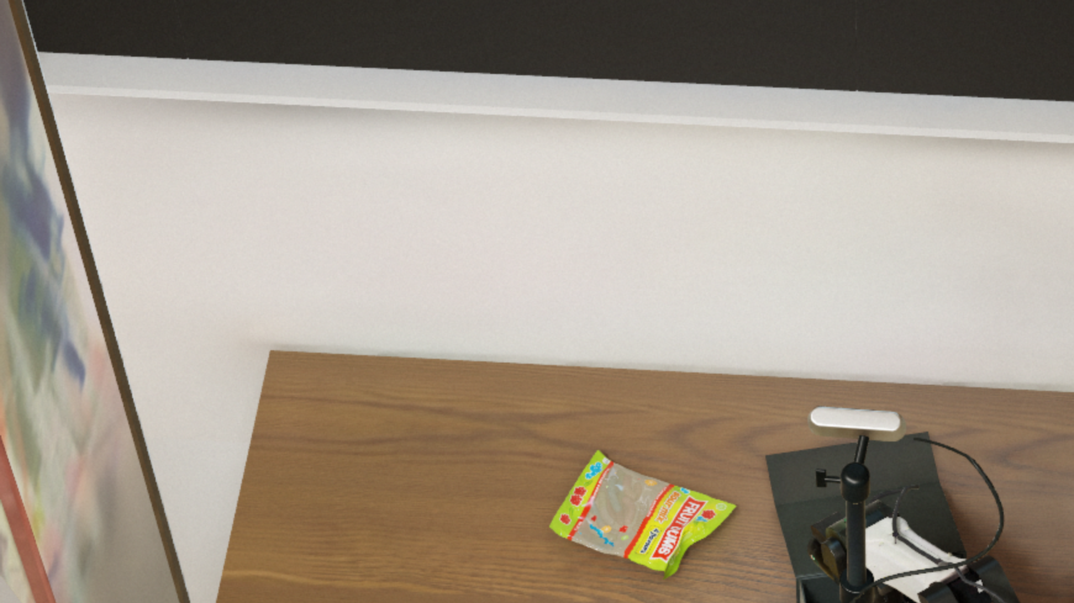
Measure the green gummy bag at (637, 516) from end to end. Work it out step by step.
True size ~ 16.9 cm
Edges: (571, 489), (697, 541)
Size in pixels = sqrt((697 - 571)**2 + (541 - 489)**2) = 136 px
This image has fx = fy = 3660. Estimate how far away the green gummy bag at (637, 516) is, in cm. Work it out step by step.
Distance from the camera = focal length * true size / size in pixels = 3660 * 16.9 / 136 = 454.8 cm
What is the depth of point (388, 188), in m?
4.43
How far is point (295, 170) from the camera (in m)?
4.42
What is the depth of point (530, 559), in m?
4.39
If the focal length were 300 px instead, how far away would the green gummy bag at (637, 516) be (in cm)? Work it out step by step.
Distance from the camera = focal length * true size / size in pixels = 300 * 16.9 / 136 = 37.3 cm
